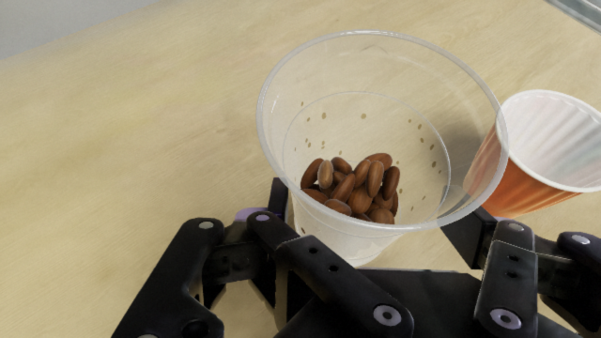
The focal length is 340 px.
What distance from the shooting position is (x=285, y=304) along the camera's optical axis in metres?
0.100

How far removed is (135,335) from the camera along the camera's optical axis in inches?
2.75

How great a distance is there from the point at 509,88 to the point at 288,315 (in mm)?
468

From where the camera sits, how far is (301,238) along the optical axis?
0.328ft

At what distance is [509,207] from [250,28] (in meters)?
0.404

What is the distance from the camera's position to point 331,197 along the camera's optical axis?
194 mm

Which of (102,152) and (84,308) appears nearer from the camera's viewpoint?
(84,308)

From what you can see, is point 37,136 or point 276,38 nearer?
point 37,136

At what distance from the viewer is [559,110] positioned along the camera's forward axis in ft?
1.004

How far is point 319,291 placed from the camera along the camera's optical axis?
3.27 inches

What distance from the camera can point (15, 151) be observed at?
1.280ft

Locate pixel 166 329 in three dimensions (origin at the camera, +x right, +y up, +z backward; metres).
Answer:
(-0.028, -0.034, -0.072)

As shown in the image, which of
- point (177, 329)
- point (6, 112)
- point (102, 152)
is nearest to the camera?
point (177, 329)

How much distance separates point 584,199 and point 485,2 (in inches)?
13.37

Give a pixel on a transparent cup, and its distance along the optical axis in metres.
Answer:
[388, 69], 0.171 metres

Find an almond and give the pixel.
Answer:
(368,170)

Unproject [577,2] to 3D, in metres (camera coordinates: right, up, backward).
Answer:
(0.447, 0.269, -0.549)

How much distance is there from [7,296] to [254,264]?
332mm

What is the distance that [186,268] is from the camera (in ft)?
0.297
